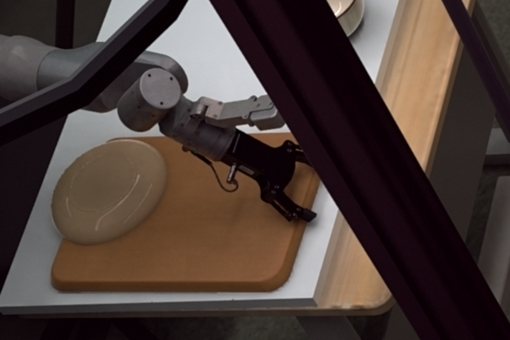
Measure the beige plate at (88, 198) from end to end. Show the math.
Physical span ~ 17.7 cm
Endpoints: (52, 219), (165, 162)
Span in pixels = sqrt((165 - 52)**2 + (219 - 162)**2) = 127 px
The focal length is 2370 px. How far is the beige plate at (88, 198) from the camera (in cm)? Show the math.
Distance = focal length * physical span / span in pixels = 2370 * 17.7 / 127 = 330.3 cm
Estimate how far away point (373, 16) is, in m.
3.365
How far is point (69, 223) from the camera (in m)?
3.287
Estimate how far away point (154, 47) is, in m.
3.506
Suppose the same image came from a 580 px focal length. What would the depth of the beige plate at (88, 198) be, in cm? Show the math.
Distance = focal length * physical span / span in pixels = 580 * 17.7 / 127 = 80.8 cm
